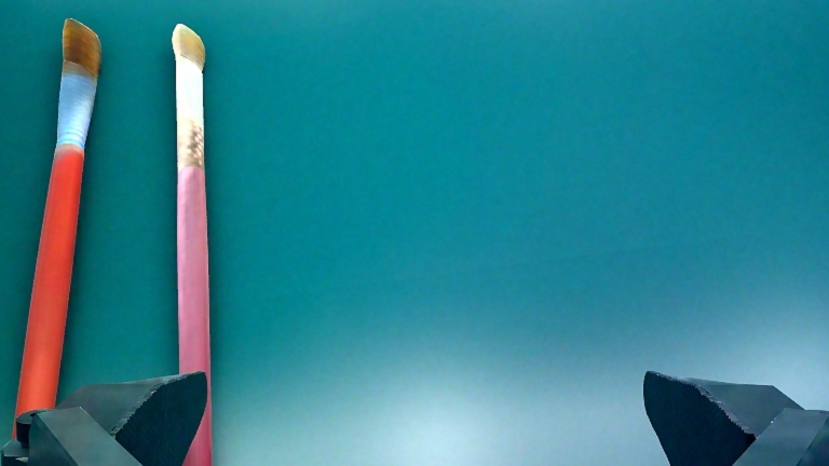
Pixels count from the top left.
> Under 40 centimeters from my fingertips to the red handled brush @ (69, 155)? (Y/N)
Y
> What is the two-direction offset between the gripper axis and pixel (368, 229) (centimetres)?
left 1.6 and up 1.9
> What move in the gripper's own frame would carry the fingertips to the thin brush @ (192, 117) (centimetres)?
left 7.3, up 5.3 and forward 12.2
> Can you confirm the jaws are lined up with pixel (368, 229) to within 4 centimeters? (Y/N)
Y
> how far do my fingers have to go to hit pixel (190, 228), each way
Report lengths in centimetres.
left 6.7, up 2.1 and forward 9.0
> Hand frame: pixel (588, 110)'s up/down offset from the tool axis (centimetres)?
up 5.5
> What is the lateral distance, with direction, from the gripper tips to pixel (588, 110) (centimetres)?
right 5.6
